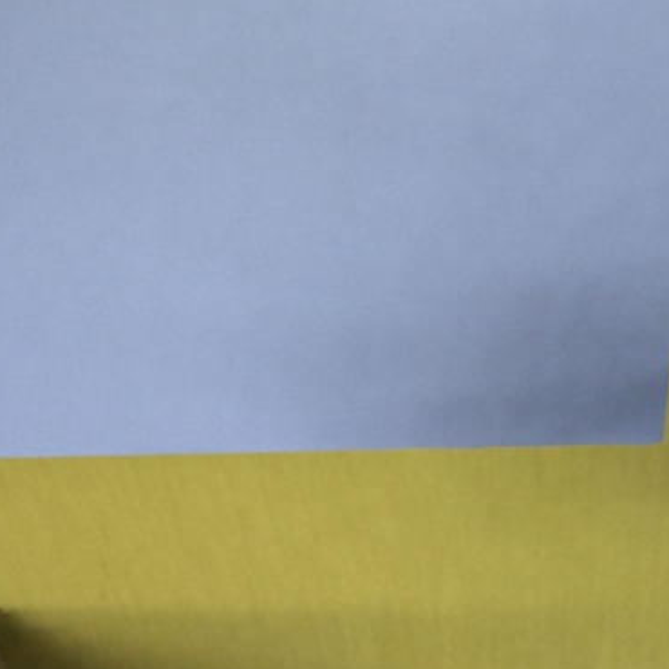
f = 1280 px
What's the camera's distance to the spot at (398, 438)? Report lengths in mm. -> 181
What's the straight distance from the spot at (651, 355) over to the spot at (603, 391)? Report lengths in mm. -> 9
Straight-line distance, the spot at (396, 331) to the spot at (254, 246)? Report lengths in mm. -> 22
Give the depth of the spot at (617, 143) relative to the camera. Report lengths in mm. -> 148
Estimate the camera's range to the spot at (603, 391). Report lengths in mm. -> 173
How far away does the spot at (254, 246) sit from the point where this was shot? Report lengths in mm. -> 160
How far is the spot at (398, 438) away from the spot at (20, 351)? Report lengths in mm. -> 53
